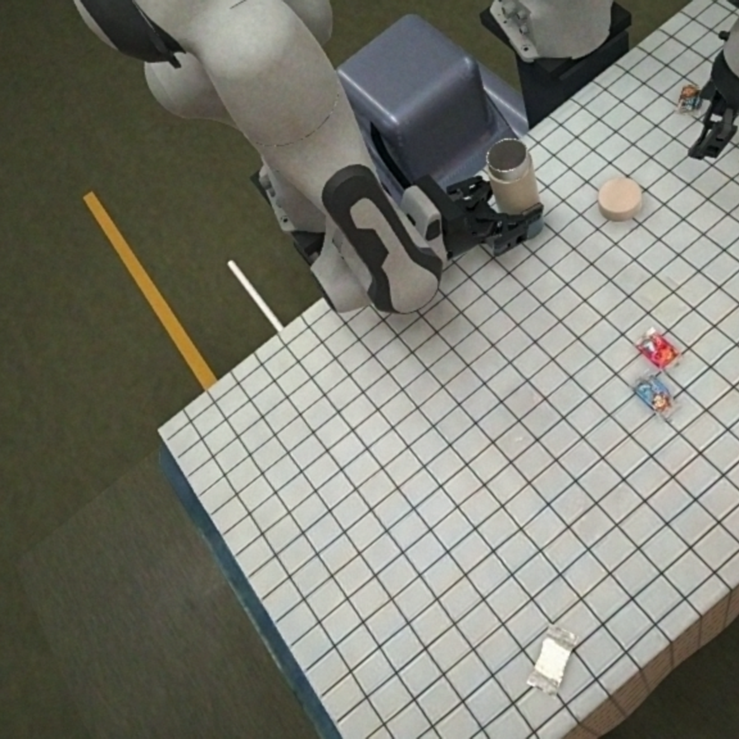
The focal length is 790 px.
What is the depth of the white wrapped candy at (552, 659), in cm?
91.2
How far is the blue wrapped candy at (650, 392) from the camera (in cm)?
104.3
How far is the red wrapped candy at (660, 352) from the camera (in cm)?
108.0
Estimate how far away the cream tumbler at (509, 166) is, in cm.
112.9
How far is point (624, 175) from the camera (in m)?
1.206
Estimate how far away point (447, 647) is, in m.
0.984
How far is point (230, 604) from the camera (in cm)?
184.7
